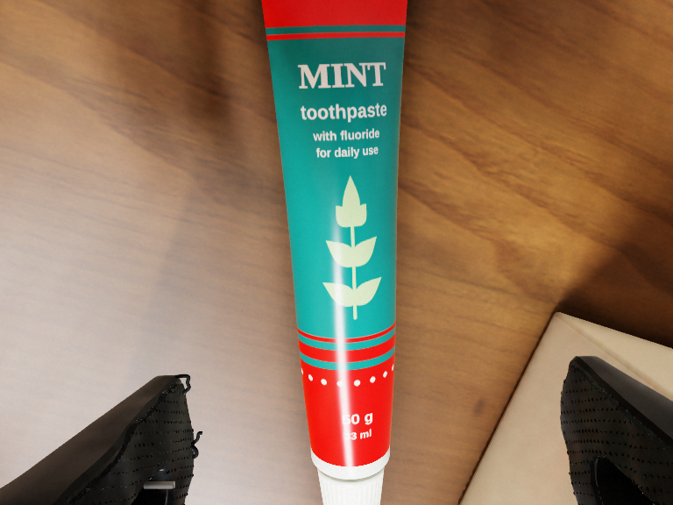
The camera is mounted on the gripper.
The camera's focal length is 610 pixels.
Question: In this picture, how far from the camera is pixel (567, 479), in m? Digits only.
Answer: 0.15

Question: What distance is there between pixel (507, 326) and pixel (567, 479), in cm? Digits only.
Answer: 4

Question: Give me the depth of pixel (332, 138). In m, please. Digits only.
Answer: 0.13

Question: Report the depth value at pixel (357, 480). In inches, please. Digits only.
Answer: 6

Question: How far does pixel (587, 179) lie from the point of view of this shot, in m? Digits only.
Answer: 0.17

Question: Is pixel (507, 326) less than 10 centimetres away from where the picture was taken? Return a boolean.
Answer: false

